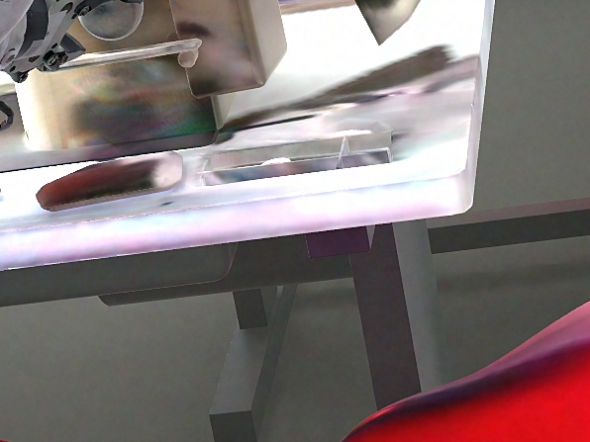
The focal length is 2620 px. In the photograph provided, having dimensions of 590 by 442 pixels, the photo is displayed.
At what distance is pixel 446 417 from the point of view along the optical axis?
1788 millimetres

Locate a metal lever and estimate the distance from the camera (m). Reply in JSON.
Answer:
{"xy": [129, 54], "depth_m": 1.825}

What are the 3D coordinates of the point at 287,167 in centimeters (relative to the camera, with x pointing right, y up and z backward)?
(-0.5, 3.6, -178.1)

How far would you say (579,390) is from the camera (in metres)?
1.766

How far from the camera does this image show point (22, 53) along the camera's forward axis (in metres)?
1.696

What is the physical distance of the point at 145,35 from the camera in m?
1.847

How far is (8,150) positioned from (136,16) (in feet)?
0.523

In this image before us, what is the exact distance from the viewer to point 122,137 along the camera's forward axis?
1.877 meters

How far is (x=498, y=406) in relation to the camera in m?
1.782

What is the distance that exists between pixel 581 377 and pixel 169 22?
14.95 inches

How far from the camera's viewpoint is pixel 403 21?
6.127 feet

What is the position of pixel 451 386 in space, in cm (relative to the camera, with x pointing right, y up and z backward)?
(10.9, -11.5, -183.3)

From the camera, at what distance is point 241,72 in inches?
72.97

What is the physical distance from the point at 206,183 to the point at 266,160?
0.169ft

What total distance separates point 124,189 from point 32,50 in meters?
0.122
